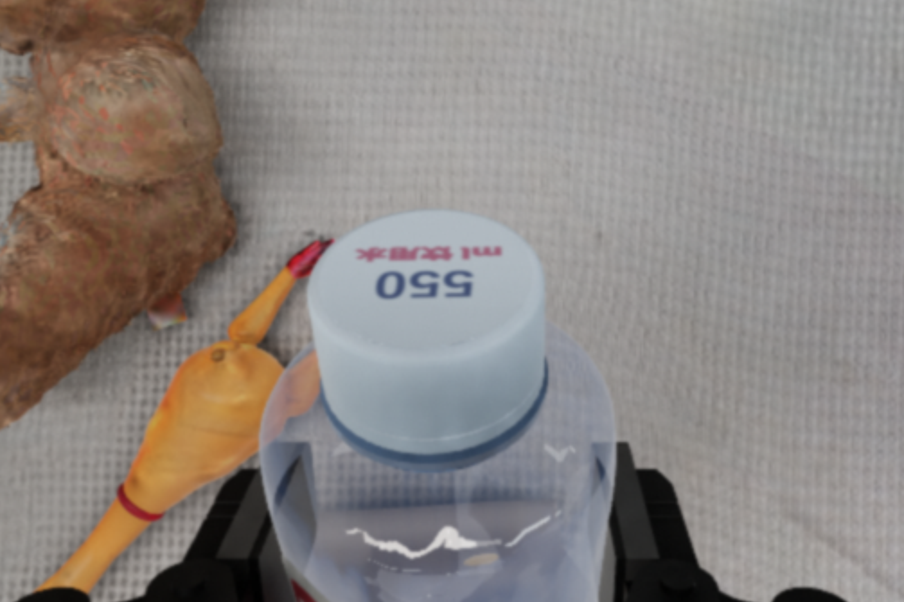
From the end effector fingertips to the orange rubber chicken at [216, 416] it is 0.401 metres.
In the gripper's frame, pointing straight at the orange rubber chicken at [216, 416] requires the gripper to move down.
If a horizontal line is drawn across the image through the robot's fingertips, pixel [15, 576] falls below it.
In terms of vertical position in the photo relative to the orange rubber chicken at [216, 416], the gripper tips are further down.
